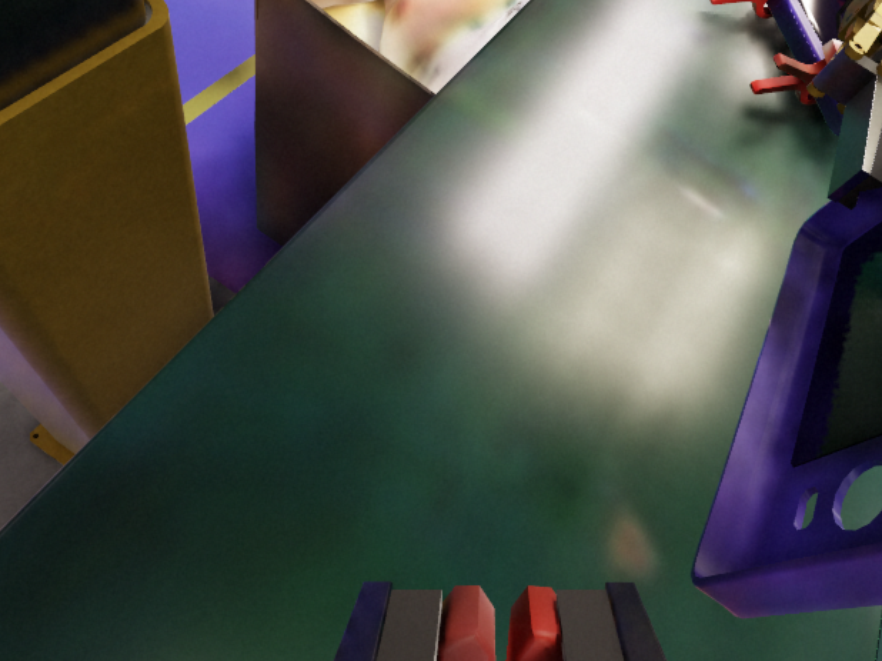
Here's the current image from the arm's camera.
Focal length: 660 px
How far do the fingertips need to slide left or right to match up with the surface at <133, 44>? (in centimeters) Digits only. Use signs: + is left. +19.1
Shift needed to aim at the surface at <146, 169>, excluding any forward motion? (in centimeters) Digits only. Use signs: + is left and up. +22.4, +5.5
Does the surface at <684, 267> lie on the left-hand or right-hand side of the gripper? right
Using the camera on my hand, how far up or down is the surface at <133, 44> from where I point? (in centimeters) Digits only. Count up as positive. +12.4
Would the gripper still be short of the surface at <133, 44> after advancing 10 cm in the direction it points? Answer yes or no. yes
